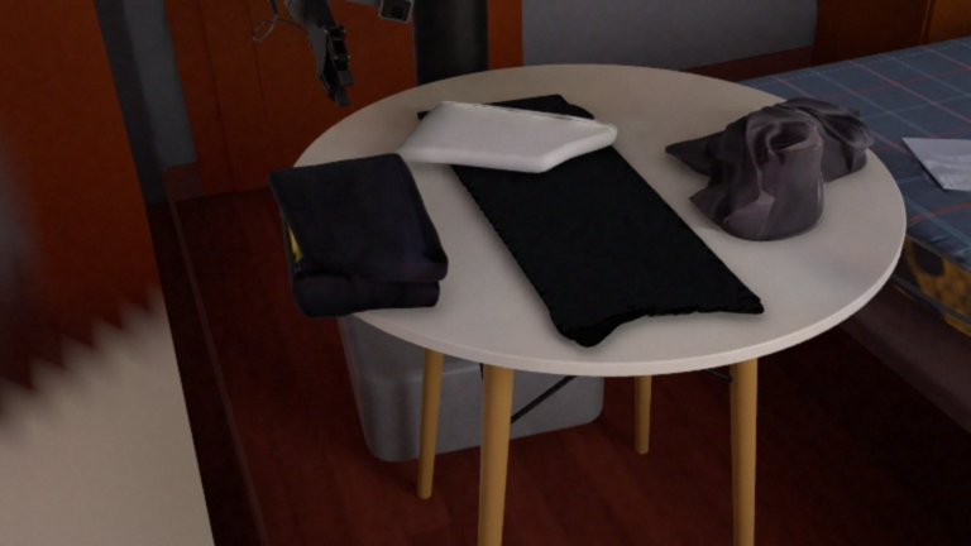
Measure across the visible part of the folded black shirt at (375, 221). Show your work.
Actual size ≈ 15.3 cm
Edge pixels: (292, 234), (428, 214)
Apparent size = √((428 − 292)² + (234 − 214)²) = 137 px
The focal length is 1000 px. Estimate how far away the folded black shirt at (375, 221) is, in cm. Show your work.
Depth = focal length × actual size / apparent size = 1000 × 15.3 / 137 = 111.7 cm
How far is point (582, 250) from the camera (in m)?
1.17
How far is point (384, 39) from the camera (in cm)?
287.6
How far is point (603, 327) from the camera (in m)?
1.04
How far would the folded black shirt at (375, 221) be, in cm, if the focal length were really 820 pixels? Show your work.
Depth = focal length × actual size / apparent size = 820 × 15.3 / 137 = 91.6 cm
